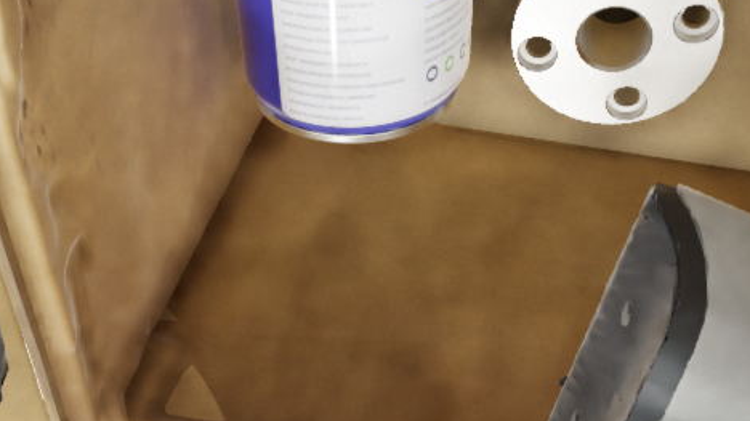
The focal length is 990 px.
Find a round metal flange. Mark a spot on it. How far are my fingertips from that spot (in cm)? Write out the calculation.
Where the fingertips would meet: at (303, 228), depth ≈ 13.2 cm
Round metal flange: at (685, 52), depth ≈ 26.5 cm
Forward = object depth - fingertip depth = 26.5 - 13.2 = 13.3 cm
Right of the fingertips ≈ 10.6 cm
Down from the fingertips ≈ -5.4 cm
Total distance = √(forward² + right² + down²) = √(13.3² + 10.6² + (-5.4)²) = 17.8 cm
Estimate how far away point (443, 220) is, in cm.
30.0
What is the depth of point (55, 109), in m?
0.201
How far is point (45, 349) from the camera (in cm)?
22.2
